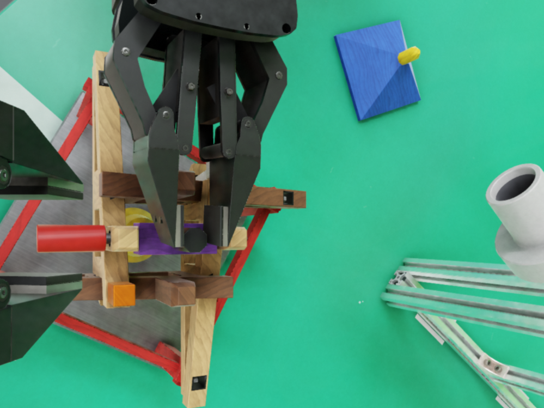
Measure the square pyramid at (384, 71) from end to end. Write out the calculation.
Real size: about 9.5 cm
Edges: (371, 26), (395, 108)
Apparent size = sqrt((395 - 371)^2 + (108 - 26)^2) = 85 px
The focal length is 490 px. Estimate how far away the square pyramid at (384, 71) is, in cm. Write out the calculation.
Distance = focal length * real size / apparent size = 490 * 9.5 / 85 = 54.8 cm
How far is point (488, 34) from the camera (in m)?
0.647
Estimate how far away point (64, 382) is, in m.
0.423
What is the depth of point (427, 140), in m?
0.603
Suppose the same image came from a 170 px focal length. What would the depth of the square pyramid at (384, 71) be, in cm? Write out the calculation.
Distance = focal length * real size / apparent size = 170 * 9.5 / 85 = 19.0 cm
